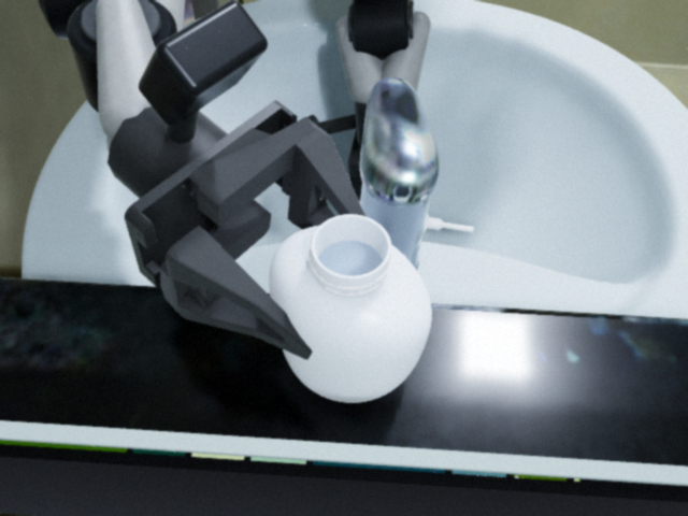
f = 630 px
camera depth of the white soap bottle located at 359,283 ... 10 inches
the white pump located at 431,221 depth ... 26 inches
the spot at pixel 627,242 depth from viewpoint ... 22 inches
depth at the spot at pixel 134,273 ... 18 inches
